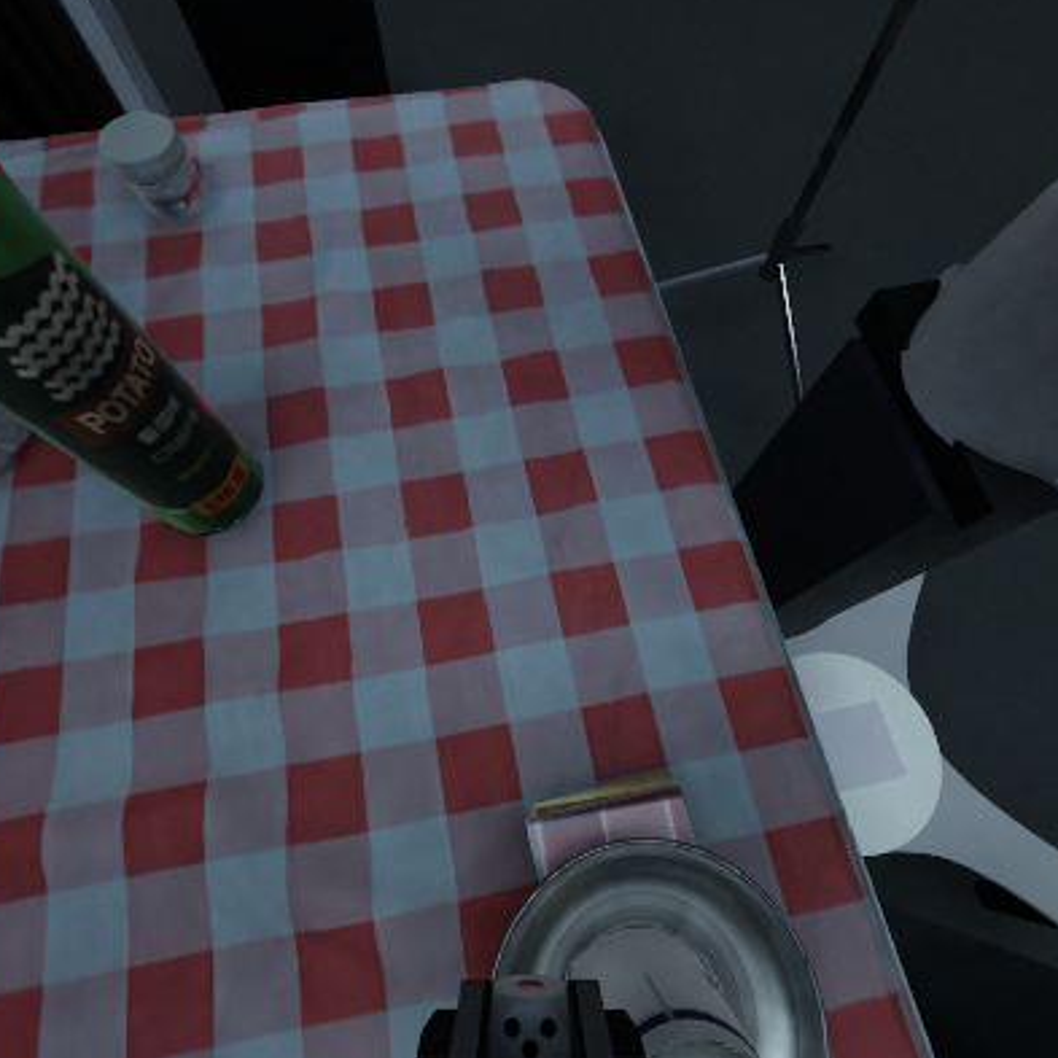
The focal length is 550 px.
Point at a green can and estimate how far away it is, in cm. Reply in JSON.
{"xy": [1, 278], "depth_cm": 18.0}
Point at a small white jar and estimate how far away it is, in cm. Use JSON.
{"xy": [176, 192], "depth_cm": 40.4}
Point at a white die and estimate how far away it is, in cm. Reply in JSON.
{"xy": [534, 1043], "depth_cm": 11.3}
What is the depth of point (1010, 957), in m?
0.52
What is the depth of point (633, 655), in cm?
31.7
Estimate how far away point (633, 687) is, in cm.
31.1
